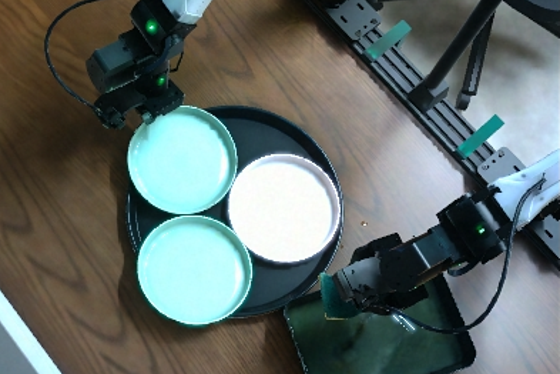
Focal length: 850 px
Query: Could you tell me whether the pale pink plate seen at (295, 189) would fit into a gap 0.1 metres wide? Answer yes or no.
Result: No.
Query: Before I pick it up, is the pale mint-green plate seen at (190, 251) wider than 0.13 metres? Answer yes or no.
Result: Yes.
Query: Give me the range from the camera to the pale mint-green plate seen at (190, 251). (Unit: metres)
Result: Approximately 1.39 metres.
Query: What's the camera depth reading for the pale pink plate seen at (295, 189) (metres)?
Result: Approximately 1.43 metres.
